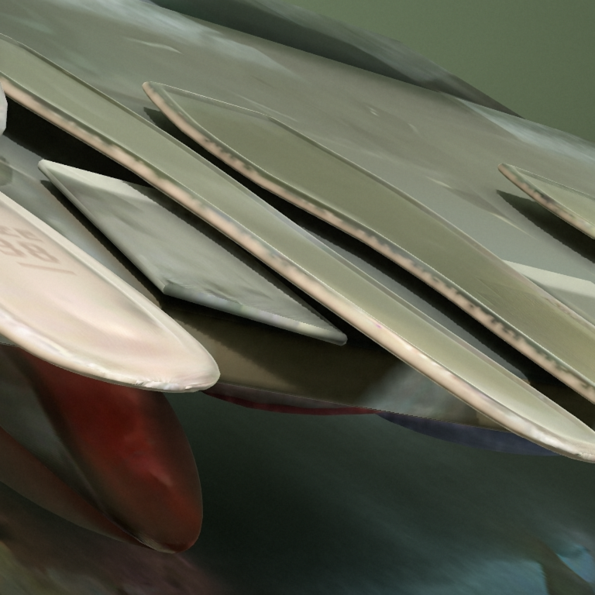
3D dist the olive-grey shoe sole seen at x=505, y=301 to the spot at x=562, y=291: 76 millimetres.
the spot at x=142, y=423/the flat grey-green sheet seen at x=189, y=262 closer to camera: The flat grey-green sheet seen at x=189, y=262.
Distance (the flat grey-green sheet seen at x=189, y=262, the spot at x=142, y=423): 1276 millimetres.
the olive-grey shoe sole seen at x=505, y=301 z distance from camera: 712 millimetres.
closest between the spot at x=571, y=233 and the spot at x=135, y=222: The spot at x=135, y=222.
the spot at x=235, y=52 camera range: 991 millimetres.
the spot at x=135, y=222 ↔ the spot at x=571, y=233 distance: 366 millimetres.
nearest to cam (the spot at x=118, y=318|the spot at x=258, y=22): The spot at x=118, y=318.
